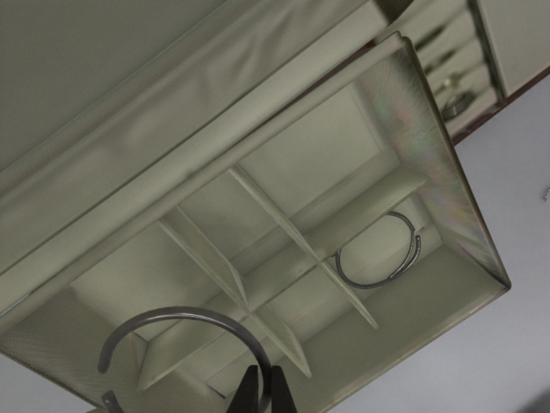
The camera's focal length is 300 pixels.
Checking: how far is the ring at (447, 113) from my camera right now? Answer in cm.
18.5
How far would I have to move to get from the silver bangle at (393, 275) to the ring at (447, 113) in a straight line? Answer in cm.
12.9
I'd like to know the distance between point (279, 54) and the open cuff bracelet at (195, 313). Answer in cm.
9.3
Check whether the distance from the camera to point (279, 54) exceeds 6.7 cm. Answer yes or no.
yes
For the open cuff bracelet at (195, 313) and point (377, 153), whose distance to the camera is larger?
point (377, 153)
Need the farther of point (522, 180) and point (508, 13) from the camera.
point (522, 180)
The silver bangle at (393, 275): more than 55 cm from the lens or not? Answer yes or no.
no
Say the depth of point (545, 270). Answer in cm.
29.2
